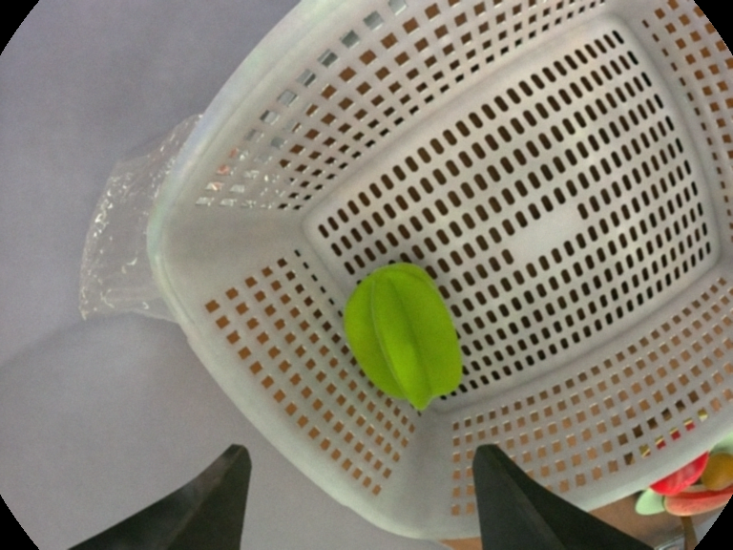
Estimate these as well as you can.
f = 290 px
How far apart are the green star fruit near (x=413, y=358) and the white plastic basket near (x=209, y=255) in real space, point to point?
[a] 179 millimeters
[b] 127 millimeters
[b] 127 millimeters

What's the distance to the point at (x=152, y=233) from the camera position?
[a] 225 millimeters
[b] 117 millimeters
[c] 435 millimeters
[b] 117 millimeters

Camera-to-point at (x=628, y=224) range?
[a] 61 millimeters
[b] 282 millimeters
[c] 131 millimeters
[c] 131 millimeters

